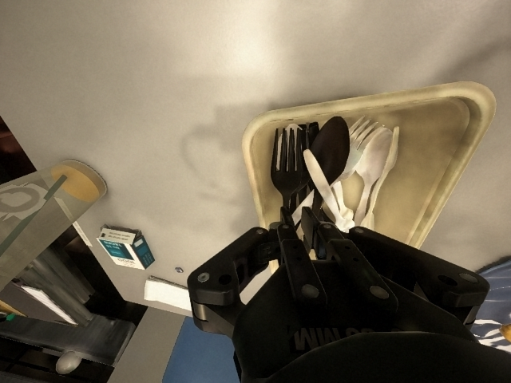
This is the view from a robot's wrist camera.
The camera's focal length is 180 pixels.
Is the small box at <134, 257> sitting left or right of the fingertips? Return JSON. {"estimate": "left"}
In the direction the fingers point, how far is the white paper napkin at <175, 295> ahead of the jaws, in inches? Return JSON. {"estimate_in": 7.7}
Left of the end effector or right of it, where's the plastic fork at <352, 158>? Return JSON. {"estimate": "right"}
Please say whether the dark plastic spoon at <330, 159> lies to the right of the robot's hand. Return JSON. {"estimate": true}
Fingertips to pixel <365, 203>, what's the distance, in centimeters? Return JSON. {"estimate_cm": 9.4}
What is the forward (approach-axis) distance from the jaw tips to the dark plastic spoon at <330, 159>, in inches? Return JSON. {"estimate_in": 0.5}
